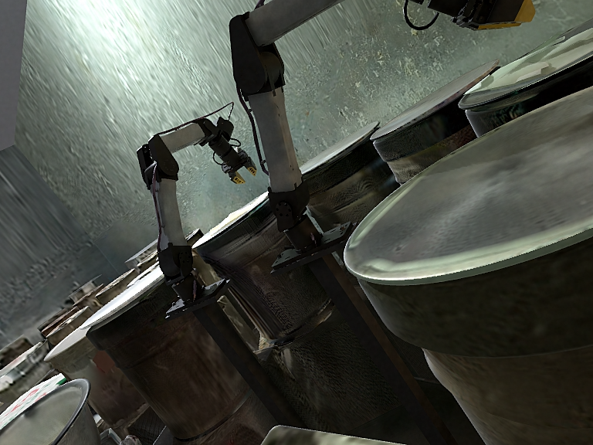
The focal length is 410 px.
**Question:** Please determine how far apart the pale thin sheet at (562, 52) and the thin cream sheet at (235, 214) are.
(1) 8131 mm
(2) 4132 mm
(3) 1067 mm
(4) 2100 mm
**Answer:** 3

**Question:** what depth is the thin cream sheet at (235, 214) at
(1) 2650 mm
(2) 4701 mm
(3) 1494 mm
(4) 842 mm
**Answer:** 3

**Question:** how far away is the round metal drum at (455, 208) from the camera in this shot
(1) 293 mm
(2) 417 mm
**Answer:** 2

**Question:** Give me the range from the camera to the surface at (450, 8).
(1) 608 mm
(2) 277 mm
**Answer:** 1

